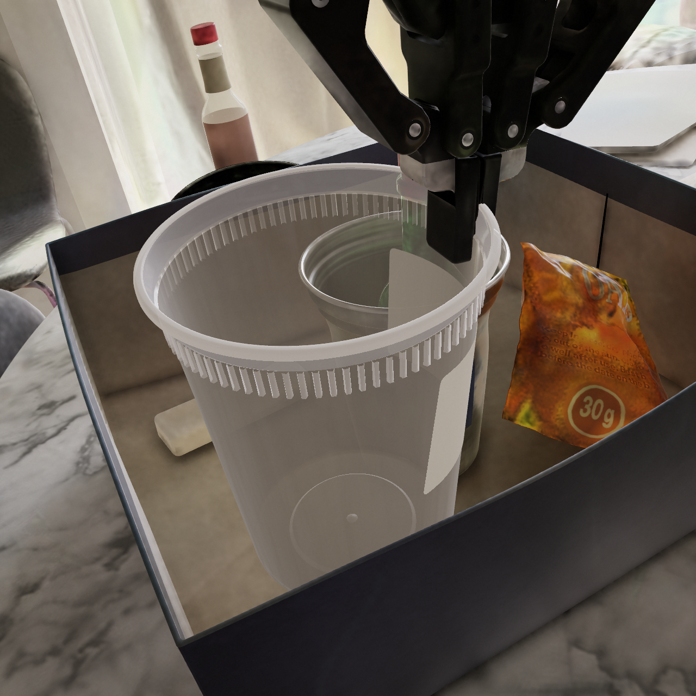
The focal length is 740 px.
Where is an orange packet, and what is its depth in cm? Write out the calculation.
Position in the image: (589, 353)
Endpoints: (581, 446), (599, 269)
Apparent span = √((599 − 581)² + (446 − 269)²) = 178 px
Physical span ≈ 8.9 cm
Distance from the camera = focal length × physical span ÷ apparent span = 740 × 8.9 ÷ 178 = 37.0 cm
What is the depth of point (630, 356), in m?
0.359
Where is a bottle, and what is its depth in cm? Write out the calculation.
Position in the image: (224, 122)
Endpoints: (202, 109), (241, 99)
Apparent span = √((241 − 202)² + (109 − 99)²) = 40 px
Physical span ≈ 3.7 cm
Distance from the camera = focal length × physical span ÷ apparent span = 740 × 3.7 ÷ 40 = 68.5 cm
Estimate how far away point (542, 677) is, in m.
0.305
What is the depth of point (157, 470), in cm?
42.1
